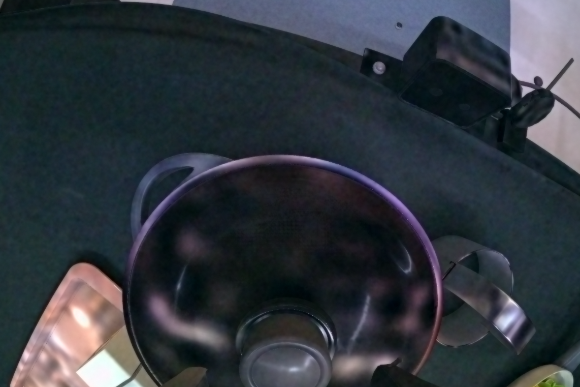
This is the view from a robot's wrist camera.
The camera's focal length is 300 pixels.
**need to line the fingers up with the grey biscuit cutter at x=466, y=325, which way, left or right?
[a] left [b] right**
[b]

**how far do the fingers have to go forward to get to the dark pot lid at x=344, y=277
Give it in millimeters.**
14 mm.

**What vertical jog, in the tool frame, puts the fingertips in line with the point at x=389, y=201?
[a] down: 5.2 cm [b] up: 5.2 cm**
[b]

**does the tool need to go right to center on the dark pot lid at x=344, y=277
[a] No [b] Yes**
[b]

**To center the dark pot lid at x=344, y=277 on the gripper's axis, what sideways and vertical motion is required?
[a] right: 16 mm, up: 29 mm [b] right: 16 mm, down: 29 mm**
[a]

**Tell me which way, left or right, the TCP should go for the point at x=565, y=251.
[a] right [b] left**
[a]

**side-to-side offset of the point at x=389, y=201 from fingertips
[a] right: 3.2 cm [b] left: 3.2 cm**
[a]

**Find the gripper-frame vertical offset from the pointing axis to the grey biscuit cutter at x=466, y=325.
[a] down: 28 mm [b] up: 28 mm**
[a]

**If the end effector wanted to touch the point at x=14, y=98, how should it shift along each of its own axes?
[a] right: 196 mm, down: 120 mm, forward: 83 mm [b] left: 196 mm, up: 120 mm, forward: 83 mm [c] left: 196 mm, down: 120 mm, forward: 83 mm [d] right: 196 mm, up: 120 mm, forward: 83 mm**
[b]

